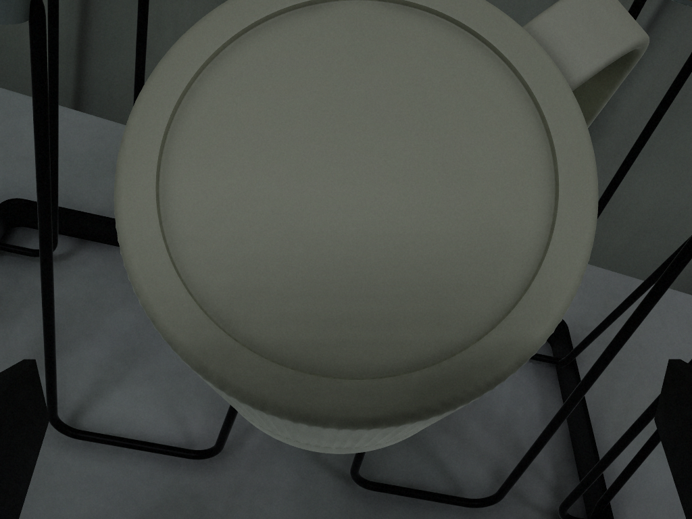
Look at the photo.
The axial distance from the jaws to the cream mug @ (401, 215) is 3 cm.
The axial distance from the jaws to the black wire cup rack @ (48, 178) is 7 cm.
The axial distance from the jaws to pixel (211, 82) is 5 cm.
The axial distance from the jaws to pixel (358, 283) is 2 cm.
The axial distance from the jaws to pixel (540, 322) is 2 cm.
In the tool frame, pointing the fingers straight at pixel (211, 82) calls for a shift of 2 cm to the left and 3 cm up.
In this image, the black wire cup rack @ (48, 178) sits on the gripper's left.
